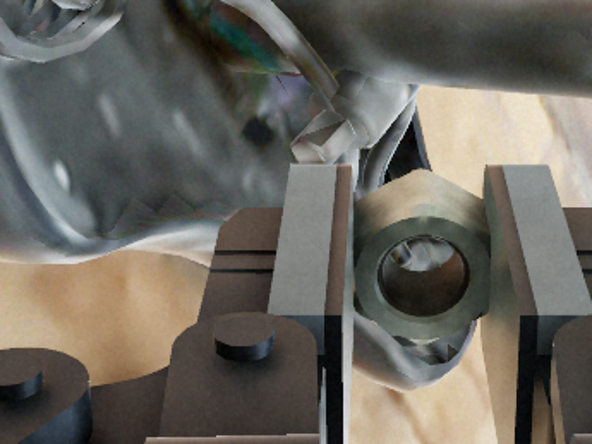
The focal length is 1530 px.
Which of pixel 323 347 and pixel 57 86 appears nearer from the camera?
pixel 323 347

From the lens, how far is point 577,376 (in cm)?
12.1

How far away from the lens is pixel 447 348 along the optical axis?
482mm

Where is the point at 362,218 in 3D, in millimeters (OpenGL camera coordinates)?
(7, 0, -163)

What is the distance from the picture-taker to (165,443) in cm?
10.6

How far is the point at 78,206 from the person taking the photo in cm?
35.6

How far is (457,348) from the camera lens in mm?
482

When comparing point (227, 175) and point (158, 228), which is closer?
point (158, 228)

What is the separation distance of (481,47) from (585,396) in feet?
0.784

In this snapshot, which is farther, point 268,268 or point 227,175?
point 227,175

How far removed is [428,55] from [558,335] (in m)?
0.240

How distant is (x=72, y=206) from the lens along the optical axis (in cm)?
35.3

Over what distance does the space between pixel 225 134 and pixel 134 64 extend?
0.129ft

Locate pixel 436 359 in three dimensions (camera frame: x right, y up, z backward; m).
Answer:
(0.044, -0.043, -0.478)

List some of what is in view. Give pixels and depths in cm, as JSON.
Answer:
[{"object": "metal nut", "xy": [405, 302], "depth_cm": 16.4}]

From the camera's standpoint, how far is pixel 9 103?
0.339 meters

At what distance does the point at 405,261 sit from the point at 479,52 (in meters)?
0.134

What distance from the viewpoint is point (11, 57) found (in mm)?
341
